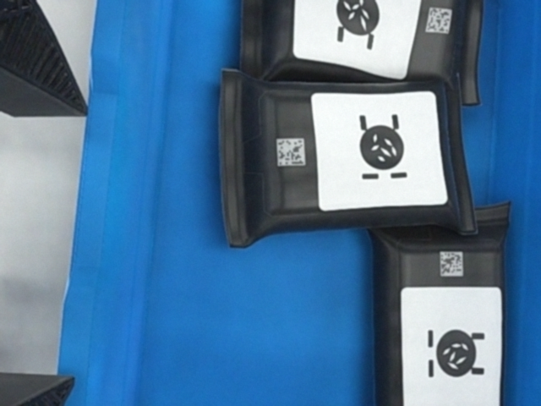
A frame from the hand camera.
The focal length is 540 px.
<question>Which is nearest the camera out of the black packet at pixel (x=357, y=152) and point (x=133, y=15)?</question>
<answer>Point (x=133, y=15).</answer>
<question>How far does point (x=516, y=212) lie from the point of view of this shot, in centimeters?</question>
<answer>29.0 cm.</answer>
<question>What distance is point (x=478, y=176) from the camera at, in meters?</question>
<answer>0.309 m.</answer>
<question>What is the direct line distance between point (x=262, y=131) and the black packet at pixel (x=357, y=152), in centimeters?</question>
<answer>4.6 cm.</answer>
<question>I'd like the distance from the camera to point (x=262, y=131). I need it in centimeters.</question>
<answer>24.8 cm.</answer>
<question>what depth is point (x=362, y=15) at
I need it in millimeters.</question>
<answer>268 mm.</answer>
